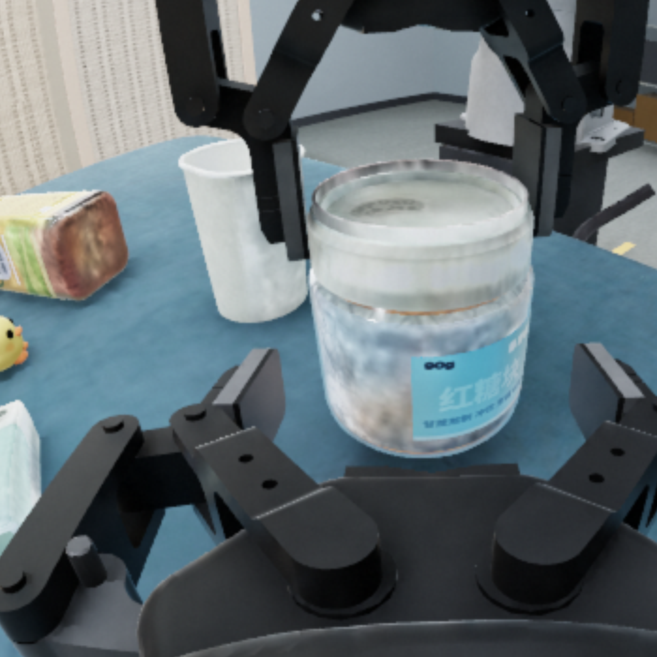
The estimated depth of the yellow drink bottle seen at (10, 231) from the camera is 11.9 inches.
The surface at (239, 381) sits 5.1 inches from the camera.
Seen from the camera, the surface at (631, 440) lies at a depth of 3.0 inches.
